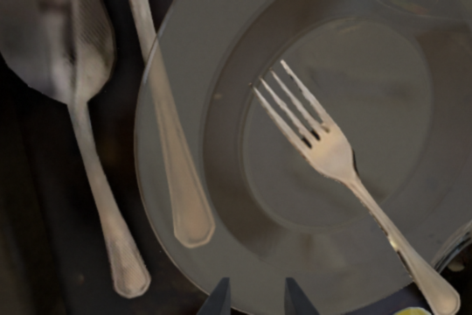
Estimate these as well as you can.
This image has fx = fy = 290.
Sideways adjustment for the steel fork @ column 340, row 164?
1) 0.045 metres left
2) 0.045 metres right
2
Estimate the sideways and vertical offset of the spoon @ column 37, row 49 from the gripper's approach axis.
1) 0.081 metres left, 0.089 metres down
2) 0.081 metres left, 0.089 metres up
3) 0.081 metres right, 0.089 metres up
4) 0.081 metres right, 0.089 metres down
2
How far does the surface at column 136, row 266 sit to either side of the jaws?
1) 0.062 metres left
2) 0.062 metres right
1
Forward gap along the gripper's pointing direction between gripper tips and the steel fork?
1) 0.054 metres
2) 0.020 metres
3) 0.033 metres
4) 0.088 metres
1
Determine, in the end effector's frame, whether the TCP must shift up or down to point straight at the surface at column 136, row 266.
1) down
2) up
1
